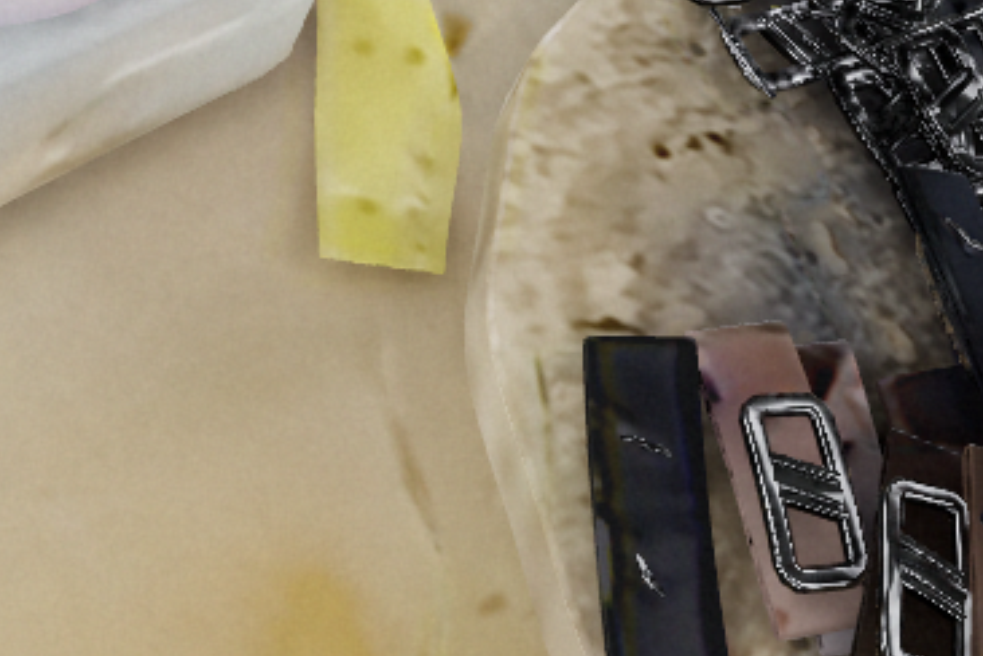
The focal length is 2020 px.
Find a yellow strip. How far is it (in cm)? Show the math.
Pixel: (371, 165)
Endpoints: (314, 126), (461, 126)
Span in pixels = 461 - 314 = 147 px
Real span ≈ 2.9 cm
Depth = focal length * real span / span in pixels = 2020 * 2.9 / 147 = 39.9 cm
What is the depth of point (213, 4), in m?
0.330
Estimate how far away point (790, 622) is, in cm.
33.1
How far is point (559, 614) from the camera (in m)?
0.332
